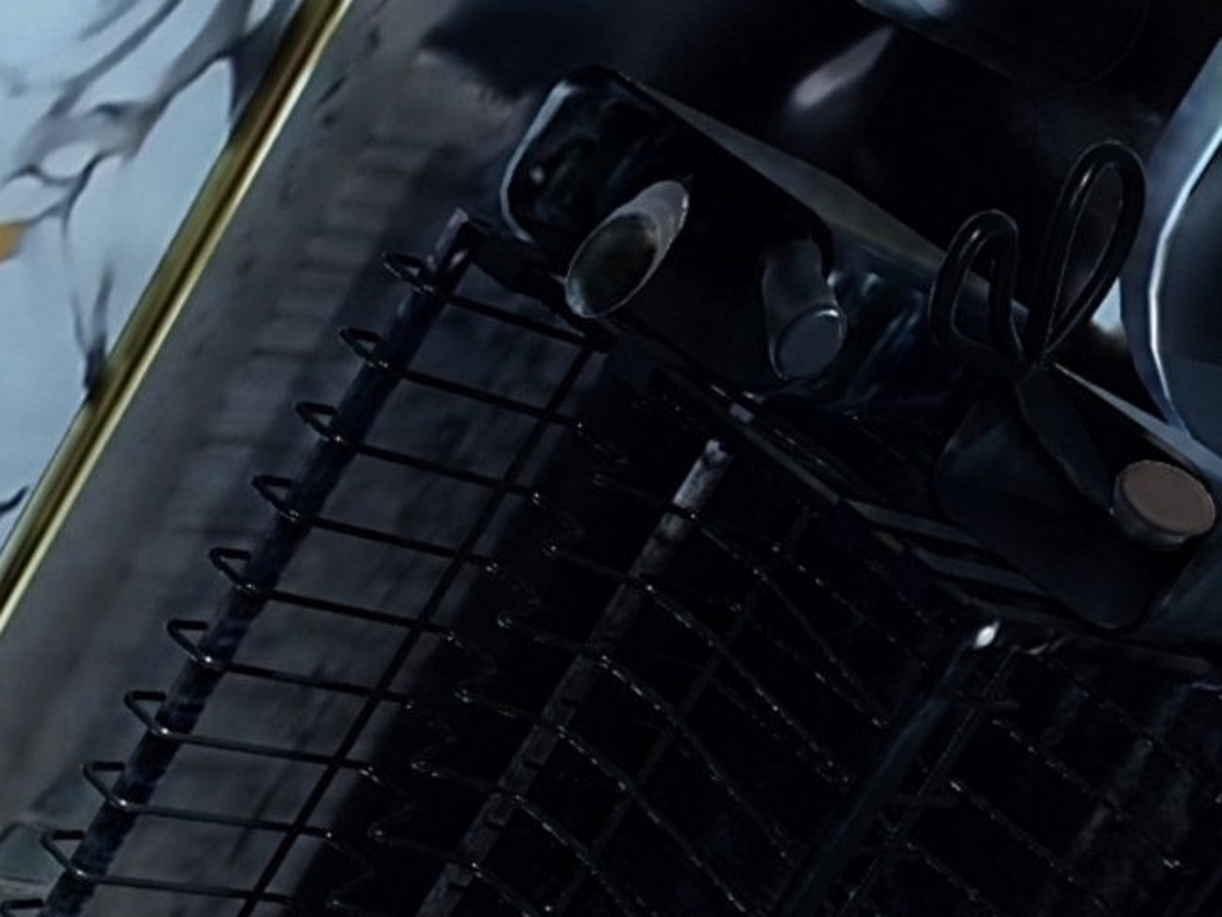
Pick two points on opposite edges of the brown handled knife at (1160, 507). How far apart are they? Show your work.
True size ~ 2.7 cm
Edges: (1115, 484), (1205, 530)
Size in pixels = sqrt((1205 - 1115)**2 + (530 - 484)**2) = 101 px
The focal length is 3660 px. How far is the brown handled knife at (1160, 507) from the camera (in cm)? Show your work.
Depth = focal length * true size / size in pixels = 3660 * 2.7 / 101 = 97.8 cm
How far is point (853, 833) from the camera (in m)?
1.01
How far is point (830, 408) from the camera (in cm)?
110.6
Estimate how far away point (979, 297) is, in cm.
113.6
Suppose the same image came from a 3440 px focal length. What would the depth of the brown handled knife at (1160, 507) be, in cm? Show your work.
Depth = focal length * true size / size in pixels = 3440 * 2.7 / 101 = 92.0 cm
